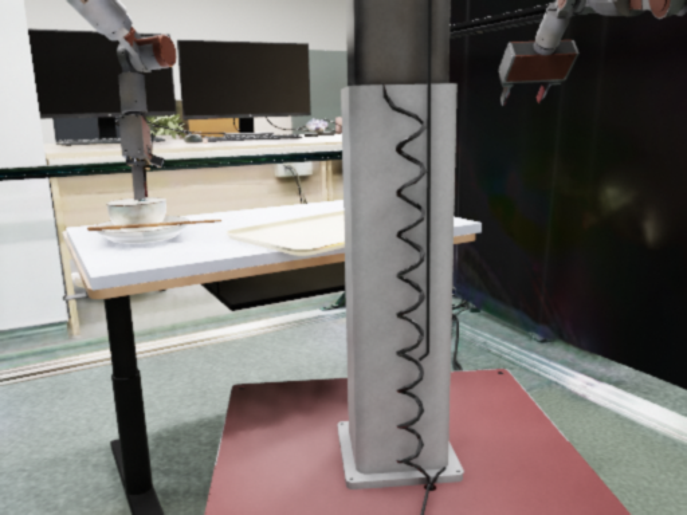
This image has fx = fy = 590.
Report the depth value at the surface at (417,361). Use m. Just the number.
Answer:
0.82
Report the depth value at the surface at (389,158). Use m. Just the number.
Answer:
0.78
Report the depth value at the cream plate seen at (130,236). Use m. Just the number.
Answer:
1.13
